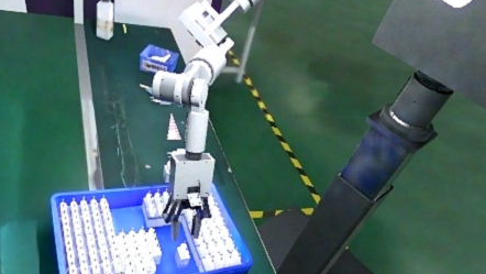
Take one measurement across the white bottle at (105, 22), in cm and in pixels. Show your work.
Real size: about 15.1 cm
Edge pixels: (105, 4), (105, 39)
Apparent size = 39 - 4 = 35 px
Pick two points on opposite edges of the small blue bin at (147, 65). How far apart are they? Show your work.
Real size: about 15.9 cm
Edge pixels: (139, 55), (175, 67)
Apparent size = sqrt((175 - 139)^2 + (67 - 55)^2) = 38 px
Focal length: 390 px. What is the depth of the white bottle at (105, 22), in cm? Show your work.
Distance = focal length * real size / apparent size = 390 * 15.1 / 35 = 168.3 cm
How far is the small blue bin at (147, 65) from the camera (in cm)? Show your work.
Distance = focal length * real size / apparent size = 390 * 15.9 / 38 = 163.2 cm
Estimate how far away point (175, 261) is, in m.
1.011
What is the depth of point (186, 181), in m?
0.852
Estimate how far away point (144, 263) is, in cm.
93.5
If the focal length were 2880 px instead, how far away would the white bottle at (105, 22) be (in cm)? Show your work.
Distance = focal length * real size / apparent size = 2880 * 15.1 / 35 = 1242.5 cm
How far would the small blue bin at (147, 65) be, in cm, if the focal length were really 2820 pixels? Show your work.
Distance = focal length * real size / apparent size = 2820 * 15.9 / 38 = 1179.9 cm
